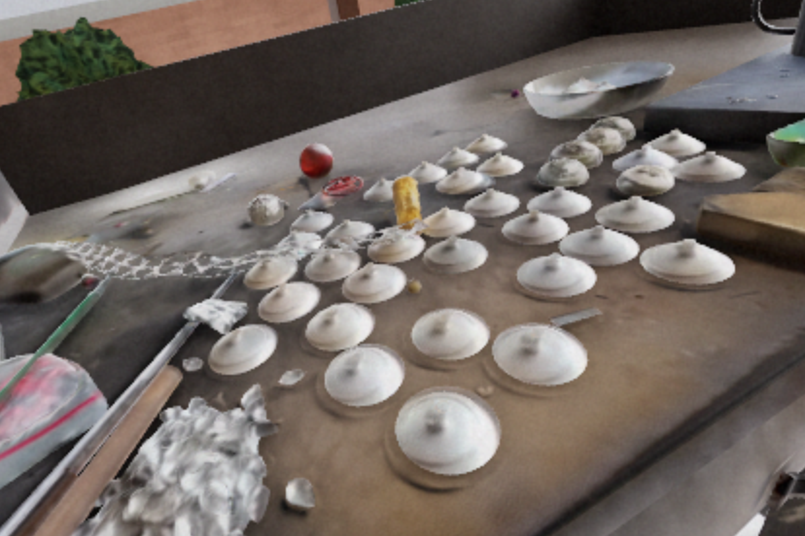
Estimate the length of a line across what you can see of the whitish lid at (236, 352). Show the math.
Real size ≈ 2.8 cm
Opposite edges: (212, 368), (275, 330)
Apparent size = √((275 - 212)² + (368 - 330)²) = 74 px
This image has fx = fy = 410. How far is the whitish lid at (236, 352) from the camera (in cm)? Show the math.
Depth = focal length · real size / apparent size = 410 · 2.8 / 74 = 15.5 cm
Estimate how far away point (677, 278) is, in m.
0.14
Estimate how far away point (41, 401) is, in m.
0.15
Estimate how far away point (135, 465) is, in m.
0.12
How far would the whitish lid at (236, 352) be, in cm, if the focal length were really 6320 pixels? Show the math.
Depth = focal length · real size / apparent size = 6320 · 2.8 / 74 = 239.1 cm
